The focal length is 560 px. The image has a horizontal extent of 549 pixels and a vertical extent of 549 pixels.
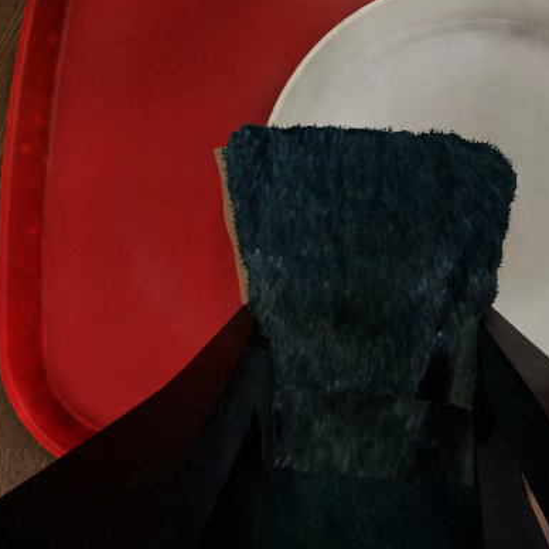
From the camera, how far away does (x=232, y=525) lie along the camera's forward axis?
0.267 feet

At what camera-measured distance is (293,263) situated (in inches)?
3.54

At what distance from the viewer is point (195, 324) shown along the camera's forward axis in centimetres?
21.2

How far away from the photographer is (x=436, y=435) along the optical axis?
0.086m

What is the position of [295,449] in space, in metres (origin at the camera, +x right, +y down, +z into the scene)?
(0.003, 0.028, 0.088)

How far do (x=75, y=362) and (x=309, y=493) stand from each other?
0.155 meters

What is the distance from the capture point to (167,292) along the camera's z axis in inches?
8.42

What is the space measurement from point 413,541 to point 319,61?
0.542 feet

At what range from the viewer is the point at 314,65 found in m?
0.195

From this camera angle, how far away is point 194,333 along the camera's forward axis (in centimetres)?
21.1

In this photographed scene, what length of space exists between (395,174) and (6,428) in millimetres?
209

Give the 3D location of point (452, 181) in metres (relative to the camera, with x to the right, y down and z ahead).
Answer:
(0.029, -0.015, 0.087)

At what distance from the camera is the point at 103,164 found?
22.1 centimetres

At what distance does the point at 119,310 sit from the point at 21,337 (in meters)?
0.043

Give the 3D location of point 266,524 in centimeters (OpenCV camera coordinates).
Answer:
(-0.2, 4.2, 8.8)

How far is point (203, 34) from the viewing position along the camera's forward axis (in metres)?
0.221
